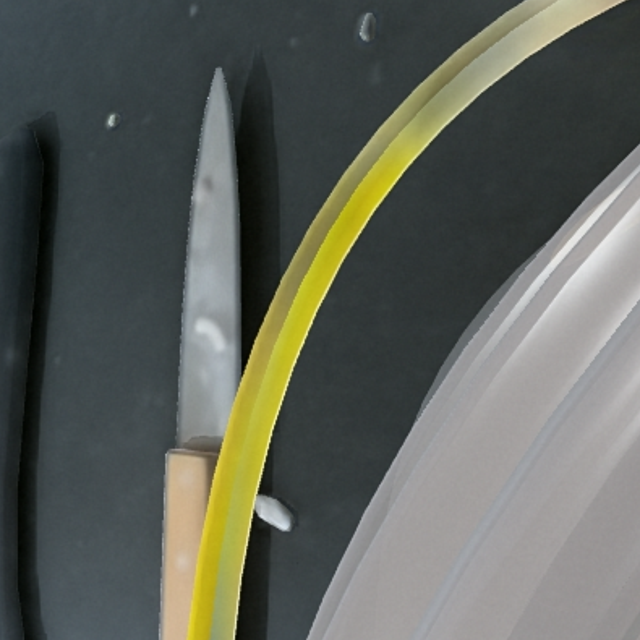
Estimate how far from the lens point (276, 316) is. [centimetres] It's about 14.4 centimetres away.
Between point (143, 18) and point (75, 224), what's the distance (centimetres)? About 9.0 centimetres, straight-line.
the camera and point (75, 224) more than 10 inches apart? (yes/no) Yes.
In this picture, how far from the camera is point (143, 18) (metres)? About 0.457 metres.
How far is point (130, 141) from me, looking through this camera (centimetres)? About 46.0 centimetres from the camera.
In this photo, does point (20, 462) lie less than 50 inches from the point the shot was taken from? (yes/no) Yes.
